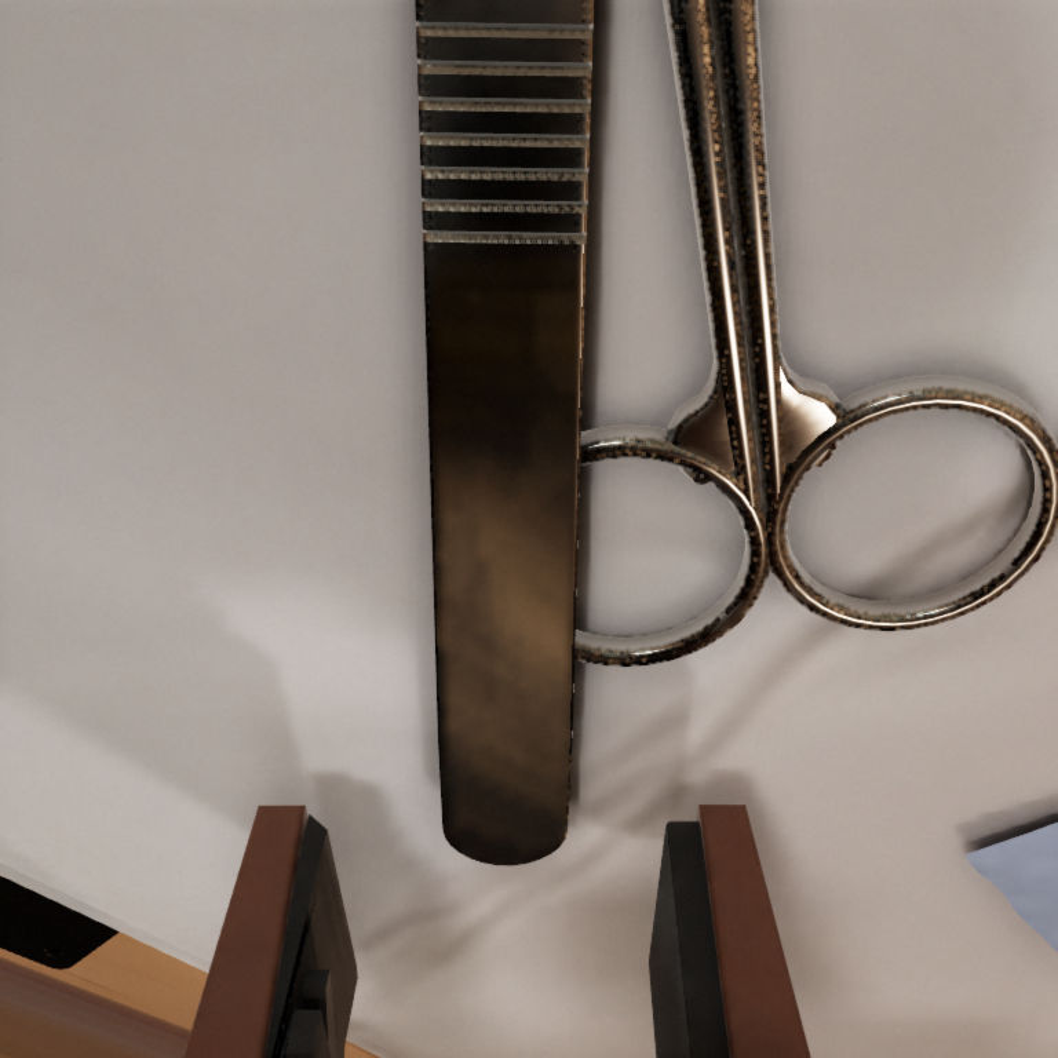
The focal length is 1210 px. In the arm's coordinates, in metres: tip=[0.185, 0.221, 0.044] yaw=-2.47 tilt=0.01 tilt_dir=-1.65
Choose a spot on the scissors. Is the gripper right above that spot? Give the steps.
Scissors: pixel (706, 51)
Where the gripper would land: (504, 844)
Offset right in the image ≈ 0.013 m
Offset up in the image ≈ 0.079 m
Image right, in the arm's axes = (cos(yaw), sin(yaw)) = (cos(-2.47), sin(-2.47)) = (-0.783, -0.622)
Image up, in the arm's axes = (-sin(yaw), cos(yaw)) = (0.622, -0.783)
Move = offset right × image right + offset up × image up = 0.013 × (-0.783, -0.622) + 0.079 × (0.622, -0.783) = (0.039, -0.070) m
Goal = tip + move = (0.185, 0.221) + (0.039, -0.070) = (0.224, 0.151) m
Distance to move = √(0.039² + (-0.070)²) = 0.080 m
Lined up (within 0.02 m)? 0.080 ≥ 0.02, so no
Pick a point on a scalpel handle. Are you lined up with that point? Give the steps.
Scalpel handle: pixel (503, 515)
Where the gripper would land: (504, 844)
Offset right in the image ≈ 0.001 m
Offset up in the image ≈ 0.044 m
Image right, in the arm's axes = (cos(yaw), sin(yaw)) = (cos(-2.47), sin(-2.47)) = (-0.783, -0.622)
Image up, in the arm's axes = (-sin(yaw), cos(yaw)) = (0.622, -0.783)
Move = offset right × image right + offset up × image up = 0.001 × (-0.783, -0.622) + 0.044 × (0.622, -0.783) = (0.027, -0.035) m
Goal = tip + move = (0.185, 0.221) + (0.027, -0.035) = (0.212, 0.186) m
Distance to move = √(0.027² + (-0.035)²) = 0.044 m
Lined up (within 0.02 m)? 0.044 ≥ 0.02, so no
